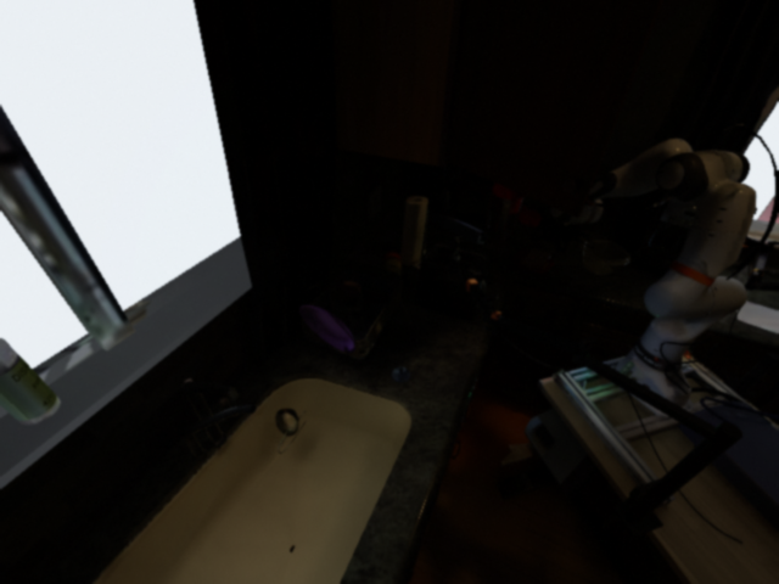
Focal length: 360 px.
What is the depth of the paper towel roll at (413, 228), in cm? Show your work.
Actual size ~ 28.1 cm
Opposite edges: (410, 265), (417, 196)
Apparent size = sqrt((417 - 410)**2 + (265 - 196)**2) = 69 px
Depth = focal length * actual size / apparent size = 360 * 28.1 / 69 = 146.6 cm
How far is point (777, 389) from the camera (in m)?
1.359
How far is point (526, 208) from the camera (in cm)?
196.2
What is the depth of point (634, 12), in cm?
59.0
